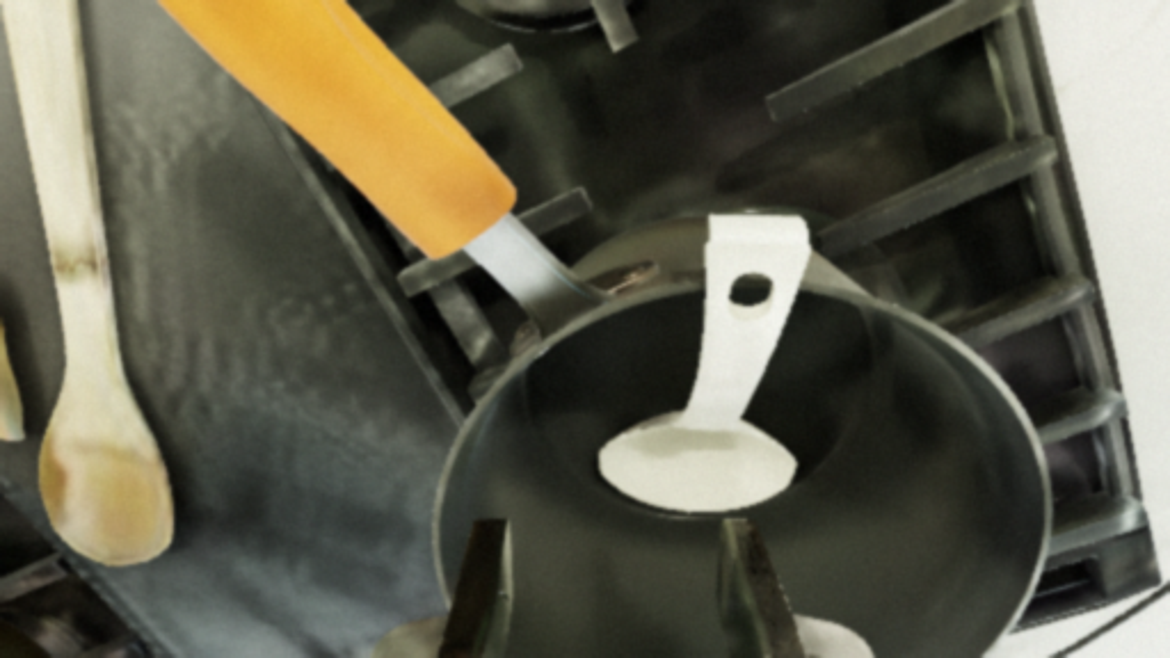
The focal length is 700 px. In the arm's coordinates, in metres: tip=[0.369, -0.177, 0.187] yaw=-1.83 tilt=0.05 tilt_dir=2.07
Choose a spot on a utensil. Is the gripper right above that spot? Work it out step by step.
Utensil: pixel (668, 446)
Going straight down, the gripper lands at: (614, 298)
Gap right in the picture ≈ 0.025 m
Gap up in the picture ≈ -0.068 m
Picture right, in the arm's axes = (cos(yaw), sin(yaw)) = (cos(-1.83), sin(-1.83)) = (-0.256, -0.967)
Picture up, in the arm's axes = (-sin(yaw), cos(yaw)) = (0.967, -0.256)
Move = gap right × picture right + gap up × picture up = 0.025 × (-0.256, -0.967) + (-0.068) × (0.967, -0.256) = (-0.072, -0.007) m
New position = tip + move = (0.369, -0.177) + (-0.072, -0.007) = (0.297, -0.184) m
Distance to move = √((-0.072)² + (-0.007)²) = 0.072 m
Lined up (within 0.02 m)? 0.072 ≥ 0.02, so no
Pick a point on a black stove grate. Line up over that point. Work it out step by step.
Black stove grate: pixel (1066, 298)
Going straight down, the gripper lands at: (614, 298)
Gap right in the picture ≈ 0.180 m
Gap up in the picture ≈ 0.003 m
Picture right, in the arm's axes = (cos(yaw), sin(yaw)) = (cos(-1.83), sin(-1.83)) = (-0.256, -0.967)
Picture up, in the arm's axes = (-sin(yaw), cos(yaw)) = (0.967, -0.256)
Move = gap right × picture right + gap up × picture up = 0.180 × (-0.256, -0.967) + 0.003 × (0.967, -0.256) = (-0.043, -0.175) m
New position = tip + move = (0.369, -0.177) + (-0.043, -0.175) = (0.326, -0.352) m
Distance to move = √((-0.043)² + (-0.175)²) = 0.180 m
Lined up before moving (within 0.02 m)? 0.180 ≥ 0.02, so no
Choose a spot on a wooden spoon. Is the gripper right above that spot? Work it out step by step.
Wooden spoon: pixel (115, 483)
Going straight down, the gripper lands at: (614, 298)
Gap right in the picture ≈ -0.237 m
Gap up in the picture ≈ -0.100 m
Picture right, in the arm's axes = (cos(yaw), sin(yaw)) = (cos(-1.83), sin(-1.83)) = (-0.256, -0.967)
Picture up, in the arm's axes = (-sin(yaw), cos(yaw)) = (0.967, -0.256)
Move = gap right × picture right + gap up × picture up = -0.237 × (-0.256, -0.967) + (-0.100) × (0.967, -0.256) = (-0.036, 0.255) m
New position = tip + move = (0.369, -0.177) + (-0.036, 0.255) = (0.333, 0.078) m
Distance to move = √((-0.036)² + 0.255²) = 0.258 m
Lined up (within 0.02 m)? 0.258 ≥ 0.02, so no
